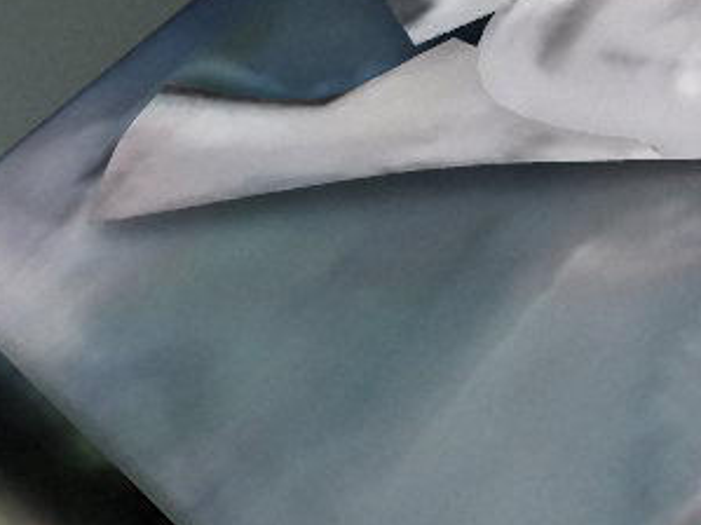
1. I'm wondering how far the spot at pixel column 329, row 355 is from the spot at pixel column 491, row 458. I need it in metres. Number only.
0.07
2. What's the range from the camera to the spot at pixel column 146, row 362? I need it in metres. Number only.
1.01
3. please estimate depth for the spot at pixel column 127, row 352
I need it in metres. Number only.
1.02
